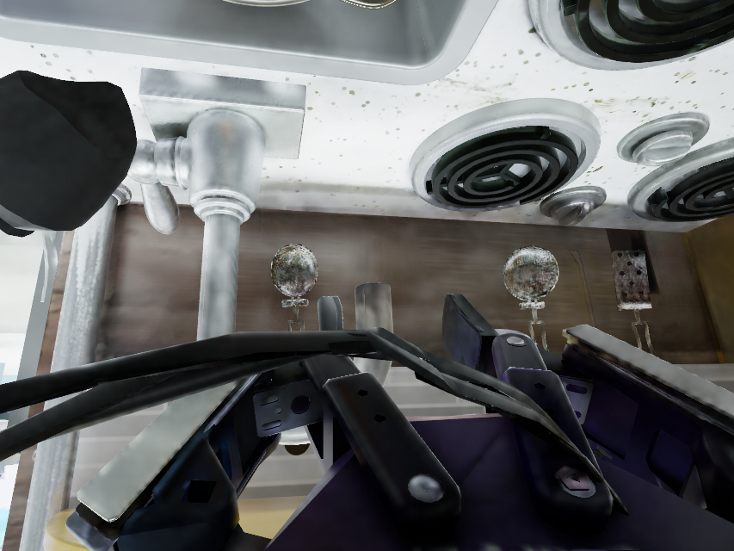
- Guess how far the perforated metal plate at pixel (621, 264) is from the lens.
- ~15.3 inches
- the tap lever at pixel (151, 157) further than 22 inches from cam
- No
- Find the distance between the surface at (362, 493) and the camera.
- ~3.1 inches
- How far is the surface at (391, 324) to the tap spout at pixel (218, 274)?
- ~3.7 inches
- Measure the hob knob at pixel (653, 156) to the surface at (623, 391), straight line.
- ~10.5 inches
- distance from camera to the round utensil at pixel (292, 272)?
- ~13.0 inches
